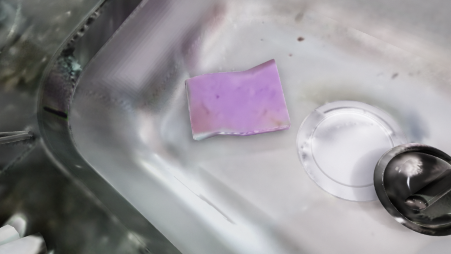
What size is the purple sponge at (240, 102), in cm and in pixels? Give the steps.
Real size ~ 10.5 cm
Edges: (189, 114), (283, 93)
Apparent size = sqrt((283 - 189)**2 + (114 - 93)**2) = 96 px
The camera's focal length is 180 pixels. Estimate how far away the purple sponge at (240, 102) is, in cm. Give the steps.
Distance from the camera = focal length * real size / apparent size = 180 * 10.5 / 96 = 19.7 cm
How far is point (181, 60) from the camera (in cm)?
21.0
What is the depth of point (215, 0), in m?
0.20
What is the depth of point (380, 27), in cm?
19.1
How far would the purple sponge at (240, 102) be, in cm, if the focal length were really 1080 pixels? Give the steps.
Distance from the camera = focal length * real size / apparent size = 1080 * 10.5 / 96 = 118.1 cm
